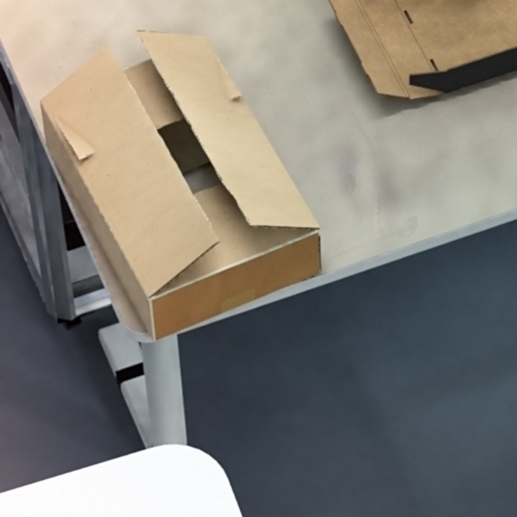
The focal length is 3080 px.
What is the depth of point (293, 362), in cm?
502.7
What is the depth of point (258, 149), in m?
4.00
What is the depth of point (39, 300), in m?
5.08
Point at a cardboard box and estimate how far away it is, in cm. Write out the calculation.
Position in the image: (228, 204)
Endpoints: (106, 45), (246, 303)
Apparent span = √((246 − 106)² + (303 − 45)²) = 294 px
True span ≈ 38.6 cm
Depth = focal length × true span / apparent span = 3080 × 38.6 / 294 = 404.4 cm
